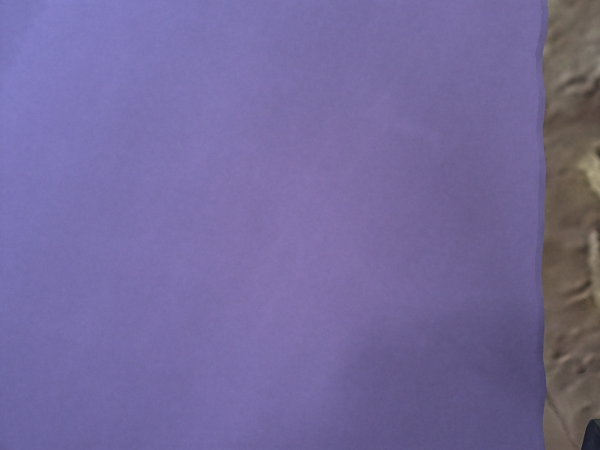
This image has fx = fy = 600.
Operator: Tell me how far into the scene pixel (230, 429) sits, measured from the camera. Use a full sentence.
Robot: The distance between the camera and pixel (230, 429) comes out to 10.2 cm.
Operator: What depth does the camera see pixel (290, 212) at? Use a full sentence.
Robot: Pixel (290, 212) has a depth from the camera of 9.7 cm.
Operator: Camera-to-pixel (105, 158) range? Use a full sentence.
Robot: From the viewpoint of this photo, pixel (105, 158) is 9.5 cm away.
Operator: Say the depth of pixel (574, 436). Use a full sentence.
Robot: The camera depth at pixel (574, 436) is 23.6 cm.
Operator: Please determine how far apart pixel (348, 305) and pixel (574, 436) are. Use a full sentence.
Robot: Measured in 3D, the distance from pixel (348, 305) to pixel (574, 436) is 18.2 cm.
Operator: Depth estimate for pixel (502, 237), please. Use a full sentence.
Robot: Measured from the camera, pixel (502, 237) is 10.0 cm away.
Operator: Find the real distance, not the image one, between pixel (290, 212) and pixel (305, 41). Use a full sentence.
Robot: A string stretched from pixel (290, 212) to pixel (305, 41) would measure 2.7 cm.
Operator: Please tell me the depth of pixel (348, 305) as seen from the camera. Use a full sentence.
Robot: Measured from the camera, pixel (348, 305) is 10.0 cm away.
